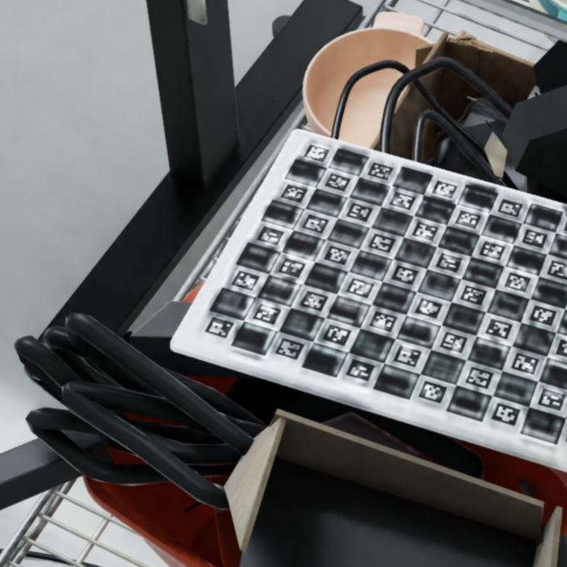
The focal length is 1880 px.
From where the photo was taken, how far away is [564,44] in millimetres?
1181

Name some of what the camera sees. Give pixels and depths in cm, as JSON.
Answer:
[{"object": "open container", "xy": [375, 525], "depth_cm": 96.7}]

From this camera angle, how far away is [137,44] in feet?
8.138

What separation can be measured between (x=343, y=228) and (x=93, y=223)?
1.299 m

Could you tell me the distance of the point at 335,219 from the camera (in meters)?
1.062

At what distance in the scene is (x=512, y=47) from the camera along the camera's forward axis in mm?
2460

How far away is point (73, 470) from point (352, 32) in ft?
1.735

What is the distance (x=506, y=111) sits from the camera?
1196mm

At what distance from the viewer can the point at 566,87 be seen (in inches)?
43.81

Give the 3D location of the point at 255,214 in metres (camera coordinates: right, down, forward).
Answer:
(-0.016, -0.039, 1.060)

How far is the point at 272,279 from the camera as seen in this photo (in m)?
1.023

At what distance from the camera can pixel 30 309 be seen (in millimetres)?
2262

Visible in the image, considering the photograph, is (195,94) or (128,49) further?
(128,49)

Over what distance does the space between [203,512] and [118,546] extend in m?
0.850

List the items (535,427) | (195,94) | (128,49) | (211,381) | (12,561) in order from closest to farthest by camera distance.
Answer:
(535,427) → (211,381) → (12,561) → (195,94) → (128,49)

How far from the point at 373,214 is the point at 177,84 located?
40.81 inches

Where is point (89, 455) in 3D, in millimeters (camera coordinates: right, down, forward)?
(-107, 95, 1035)

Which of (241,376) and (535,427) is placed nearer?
(535,427)
